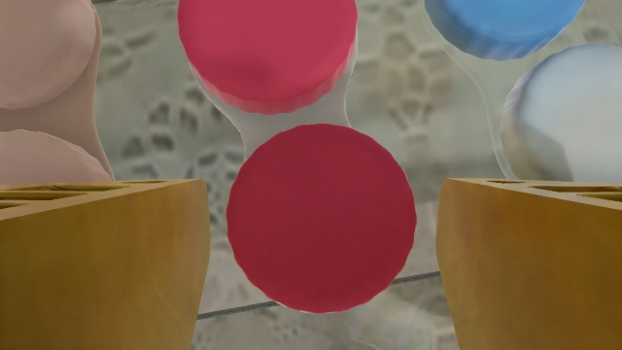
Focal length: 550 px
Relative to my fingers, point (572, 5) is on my right.
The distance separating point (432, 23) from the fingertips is 3.8 cm.
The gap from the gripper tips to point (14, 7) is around 5.8 cm.
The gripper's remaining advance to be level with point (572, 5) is 0.8 cm.
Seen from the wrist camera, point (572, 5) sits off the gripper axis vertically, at 3.2 cm up.
